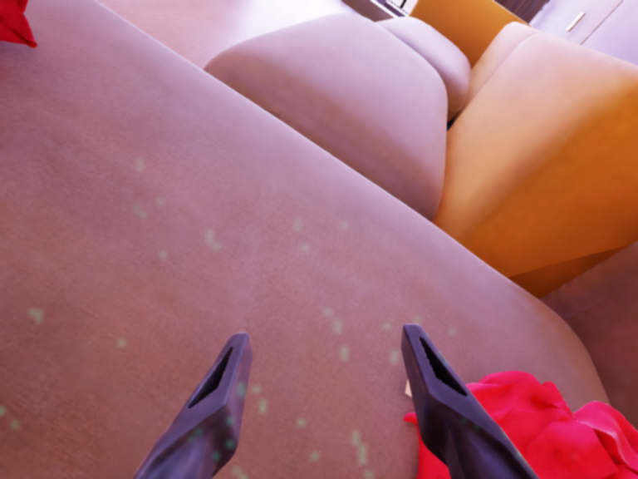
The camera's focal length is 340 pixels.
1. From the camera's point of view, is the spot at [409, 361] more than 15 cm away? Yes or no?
No.
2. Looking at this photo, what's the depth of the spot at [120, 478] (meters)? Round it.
Roughly 0.19 m.
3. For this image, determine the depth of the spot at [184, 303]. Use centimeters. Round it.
Roughly 24 cm.
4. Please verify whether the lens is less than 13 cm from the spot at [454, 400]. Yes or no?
Yes.
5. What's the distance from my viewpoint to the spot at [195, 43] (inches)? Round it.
Roughly 53 in.
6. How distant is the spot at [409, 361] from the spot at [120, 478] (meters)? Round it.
Roughly 0.20 m.
